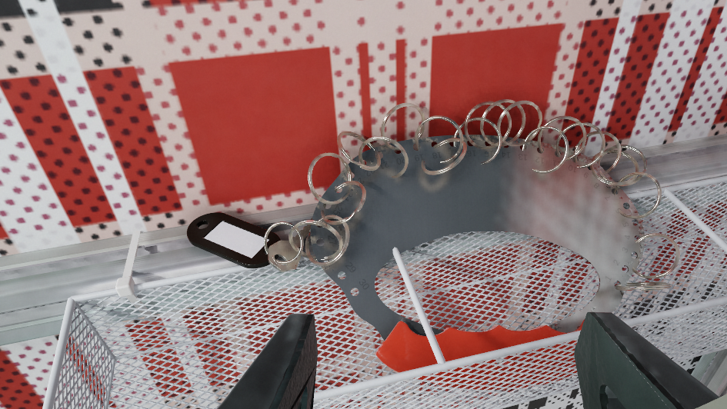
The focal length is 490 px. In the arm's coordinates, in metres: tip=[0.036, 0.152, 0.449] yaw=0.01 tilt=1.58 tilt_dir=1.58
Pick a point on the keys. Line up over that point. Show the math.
Keys: pixel (247, 243)
Spot straight below the gripper: below the image
Error right in the image ≈ -0.080 m
Error up in the image ≈ 0.105 m
Image right, in the arm's axes = (cos(yaw), sin(yaw)) = (cos(0.01), sin(0.01)) = (1.000, 0.010)
Image up, in the arm's axes = (-sin(yaw), cos(yaw)) = (-0.010, 1.000)
Move = error right × image right + error up × image up = -0.080 × (1.000, 0.010) + 0.105 × (-0.010, 1.000) = (-0.081, 0.104) m
Target = tip + move = (0.036, 0.152) + (-0.081, 0.104) = (-0.045, 0.256) m
Length of the move = √((-0.081)² + 0.104²) = 0.132 m
Lined up before moving (within 0.02 m)? 0.132 ≥ 0.02, so no
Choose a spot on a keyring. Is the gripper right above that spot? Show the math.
Keyring: pixel (361, 213)
Spot straight below the gripper: below the image
Error right in the image ≈ -0.028 m
Error up in the image ≈ 0.118 m
Image right, in the arm's axes = (cos(yaw), sin(yaw)) = (cos(0.01), sin(0.01)) = (1.000, 0.010)
Image up, in the arm's axes = (-sin(yaw), cos(yaw)) = (-0.010, 1.000)
Move = error right × image right + error up × image up = -0.028 × (1.000, 0.010) + 0.118 × (-0.010, 1.000) = (-0.029, 0.118) m
Target = tip + move = (0.036, 0.152) + (-0.029, 0.118) = (0.007, 0.270) m
Length of the move = √((-0.029)² + 0.118²) = 0.122 m
Lined up (within 0.02 m)? 0.122 ≥ 0.02, so no
